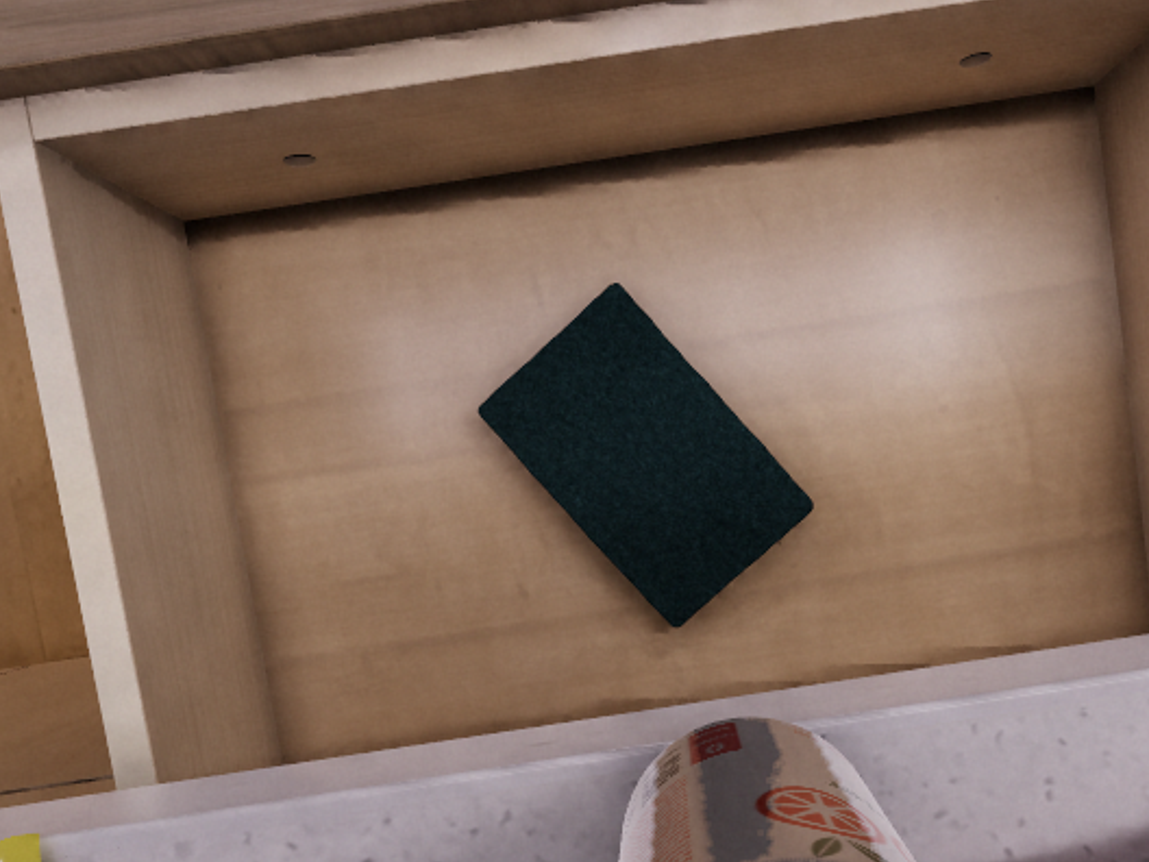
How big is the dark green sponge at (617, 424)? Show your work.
Real size ≈ 10.8 cm
Endpoints: (546, 345), (746, 569)
Apparent size = √((746 - 546)² + (569 - 345)²) = 300 px
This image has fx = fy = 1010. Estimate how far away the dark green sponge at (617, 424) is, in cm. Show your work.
Distance = focal length · real size / apparent size = 1010 · 10.8 / 300 = 36.4 cm
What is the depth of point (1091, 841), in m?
0.237
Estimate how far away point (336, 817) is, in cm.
23.4
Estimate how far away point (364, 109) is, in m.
0.295
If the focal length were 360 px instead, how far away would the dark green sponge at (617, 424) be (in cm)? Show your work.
Distance = focal length · real size / apparent size = 360 · 10.8 / 300 = 13.0 cm
